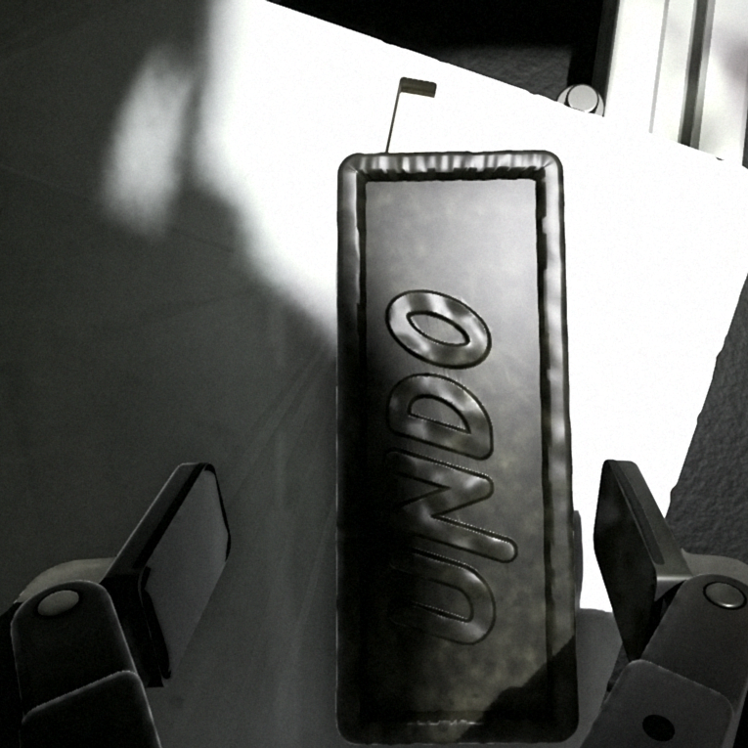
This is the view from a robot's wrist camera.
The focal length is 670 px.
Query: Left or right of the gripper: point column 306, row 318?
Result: Left
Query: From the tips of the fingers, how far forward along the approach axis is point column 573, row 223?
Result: Approx. 5.0 centimetres
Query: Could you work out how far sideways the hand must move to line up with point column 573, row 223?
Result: Right: 3.9 centimetres
